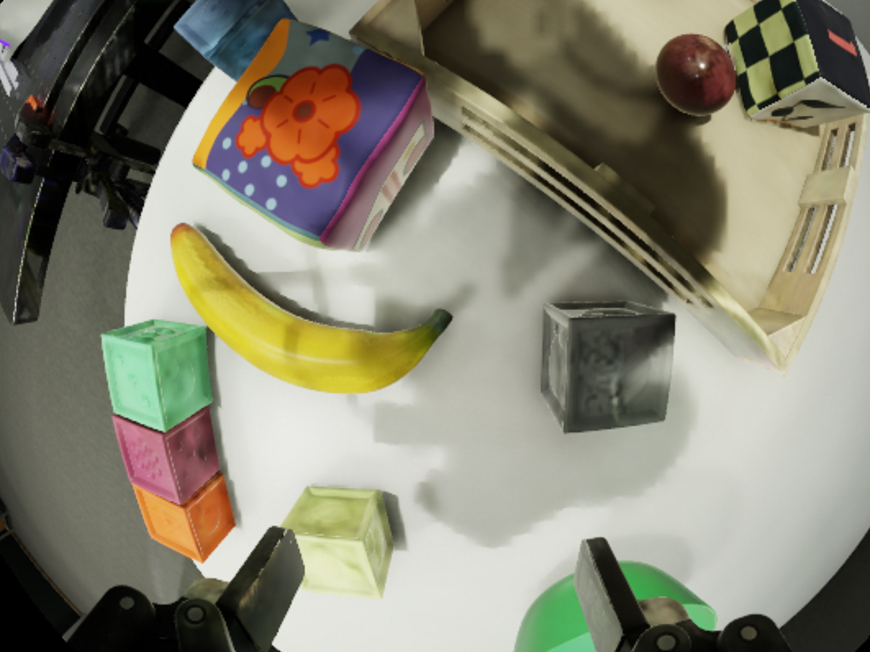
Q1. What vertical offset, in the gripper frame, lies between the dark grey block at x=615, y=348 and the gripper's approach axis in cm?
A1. 5.0cm up.

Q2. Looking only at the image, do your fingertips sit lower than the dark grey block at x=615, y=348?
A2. Yes.

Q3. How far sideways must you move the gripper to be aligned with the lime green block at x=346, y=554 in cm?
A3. About 5.7cm to the left.

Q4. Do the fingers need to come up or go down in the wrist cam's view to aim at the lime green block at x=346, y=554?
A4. Down in the wrist-cam view.

